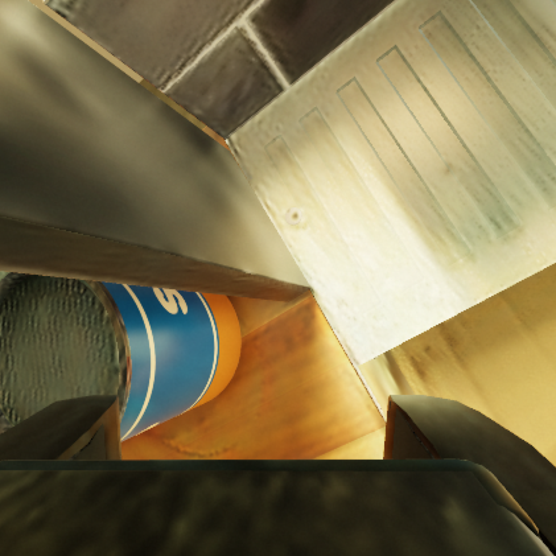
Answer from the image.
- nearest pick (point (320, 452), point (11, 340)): point (11, 340)
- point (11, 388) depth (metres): 0.135
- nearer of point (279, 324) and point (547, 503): point (547, 503)
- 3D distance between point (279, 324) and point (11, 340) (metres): 0.101
